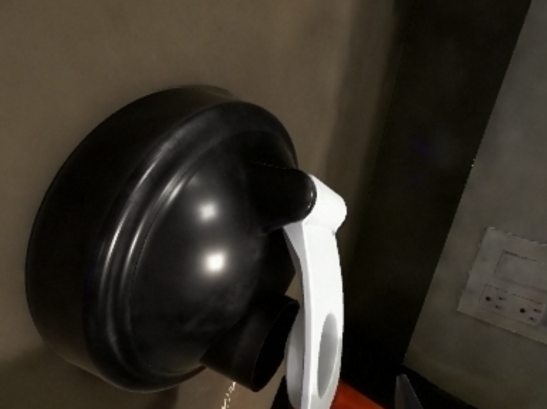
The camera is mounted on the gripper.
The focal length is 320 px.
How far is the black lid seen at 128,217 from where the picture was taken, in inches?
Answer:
2.8 in
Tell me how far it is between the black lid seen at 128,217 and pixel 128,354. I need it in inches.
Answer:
1.4 in
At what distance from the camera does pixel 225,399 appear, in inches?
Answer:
7.4 in
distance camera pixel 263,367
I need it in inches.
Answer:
4.2 in
